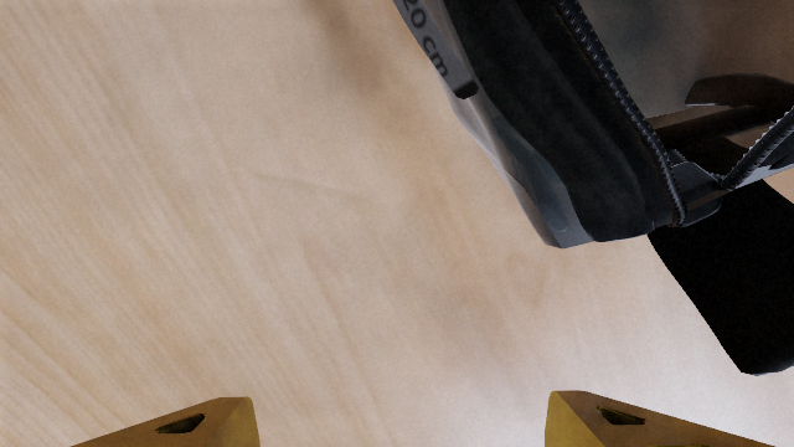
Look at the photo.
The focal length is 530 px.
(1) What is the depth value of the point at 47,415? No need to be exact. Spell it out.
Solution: Nineteen centimetres
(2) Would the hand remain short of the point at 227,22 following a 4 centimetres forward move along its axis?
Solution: Yes
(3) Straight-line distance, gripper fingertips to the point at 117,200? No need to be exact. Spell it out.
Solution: Eleven centimetres
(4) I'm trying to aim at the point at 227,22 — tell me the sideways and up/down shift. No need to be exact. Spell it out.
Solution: Four centimetres left; six centimetres up
